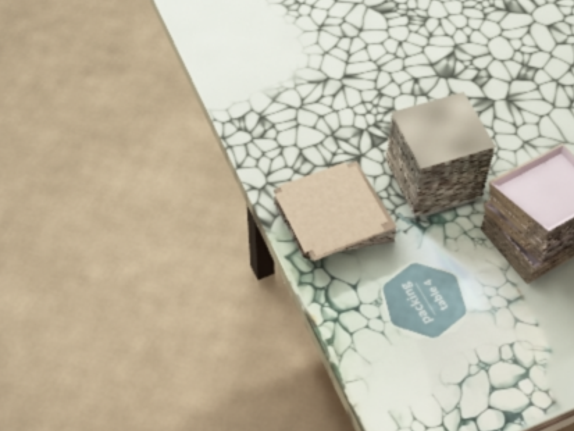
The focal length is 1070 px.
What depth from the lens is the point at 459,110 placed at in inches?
55.91

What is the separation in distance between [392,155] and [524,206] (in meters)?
0.214

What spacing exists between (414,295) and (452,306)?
5.1 centimetres

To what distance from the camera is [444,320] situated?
1.376 metres

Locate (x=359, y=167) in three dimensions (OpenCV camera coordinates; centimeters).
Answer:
(10.0, -6.6, 146.0)

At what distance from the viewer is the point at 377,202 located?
56.22 inches

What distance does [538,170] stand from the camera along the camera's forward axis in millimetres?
1377

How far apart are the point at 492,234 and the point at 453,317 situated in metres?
0.132

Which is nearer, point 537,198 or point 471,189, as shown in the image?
point 537,198

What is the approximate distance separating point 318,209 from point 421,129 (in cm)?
17.2

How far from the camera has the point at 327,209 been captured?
1.420 meters

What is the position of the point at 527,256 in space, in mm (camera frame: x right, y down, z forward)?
(315, 54, 1394)

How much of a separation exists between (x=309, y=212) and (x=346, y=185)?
0.220 ft

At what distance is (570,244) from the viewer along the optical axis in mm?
1387

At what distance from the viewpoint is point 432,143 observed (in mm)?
1389

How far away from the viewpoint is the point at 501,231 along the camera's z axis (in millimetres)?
1407

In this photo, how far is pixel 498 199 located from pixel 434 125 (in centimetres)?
13.0

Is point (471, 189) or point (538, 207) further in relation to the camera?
point (471, 189)

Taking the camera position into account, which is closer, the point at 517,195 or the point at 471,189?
the point at 517,195

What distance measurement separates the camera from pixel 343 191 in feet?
4.713

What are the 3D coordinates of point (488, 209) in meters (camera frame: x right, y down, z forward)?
(0.266, -0.008, 1.401)
